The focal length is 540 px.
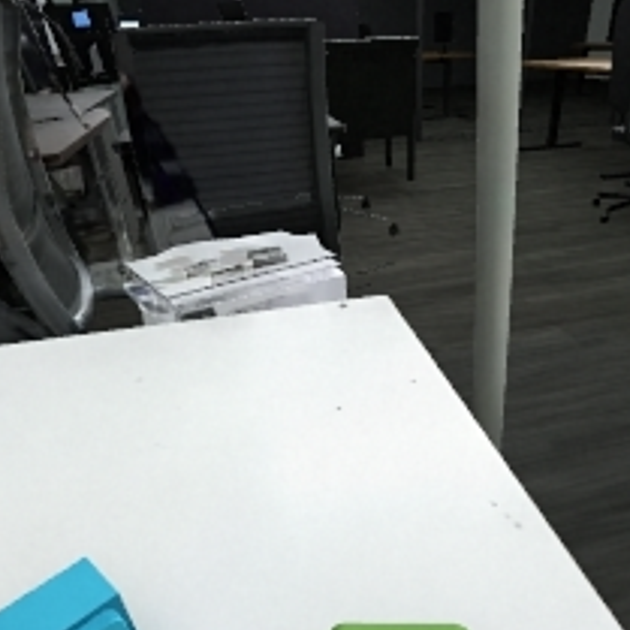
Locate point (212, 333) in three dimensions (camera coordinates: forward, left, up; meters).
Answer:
(0.352, 0.061, -0.020)

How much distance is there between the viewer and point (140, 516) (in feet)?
0.682

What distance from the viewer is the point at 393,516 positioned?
0.633ft

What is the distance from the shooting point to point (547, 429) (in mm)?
1511

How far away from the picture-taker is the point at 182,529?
199 millimetres

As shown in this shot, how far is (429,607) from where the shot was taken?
0.156 meters

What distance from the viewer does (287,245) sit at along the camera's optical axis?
3.343ft

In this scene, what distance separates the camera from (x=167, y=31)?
1.272 metres

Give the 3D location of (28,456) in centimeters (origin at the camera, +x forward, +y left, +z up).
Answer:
(25.1, 12.7, -7.0)

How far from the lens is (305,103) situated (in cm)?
139.0

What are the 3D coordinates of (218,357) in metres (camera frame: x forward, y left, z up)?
(0.322, 0.053, -0.032)

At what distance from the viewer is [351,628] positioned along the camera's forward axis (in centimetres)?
9.1
